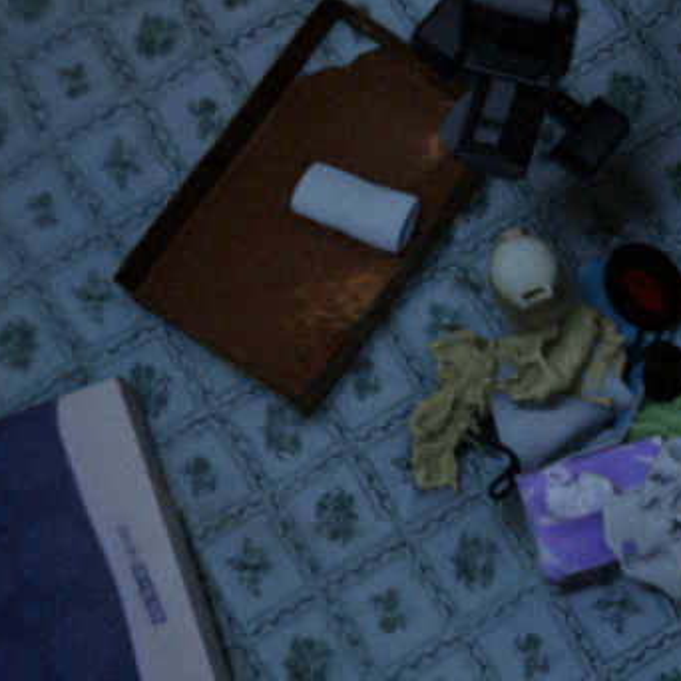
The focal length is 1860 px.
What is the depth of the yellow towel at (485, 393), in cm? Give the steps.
Actual size ≈ 20.9 cm
Edge pixels: (412, 434), (615, 322)
Apparent size = √((615 - 412)² + (434 - 322)²) = 232 px
Distance from the camera = focal length × actual size / apparent size = 1860 × 20.9 / 232 = 167.6 cm
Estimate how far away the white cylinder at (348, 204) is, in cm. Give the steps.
Actual size ≈ 11.6 cm
Edge pixels: (296, 186), (413, 228)
Apparent size = √((413 - 296)² + (228 - 186)²) = 124 px
Distance from the camera = focal length × actual size / apparent size = 1860 × 11.6 / 124 = 174.0 cm
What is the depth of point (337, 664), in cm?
165.7
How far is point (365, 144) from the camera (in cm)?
176.6
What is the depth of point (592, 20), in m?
1.79
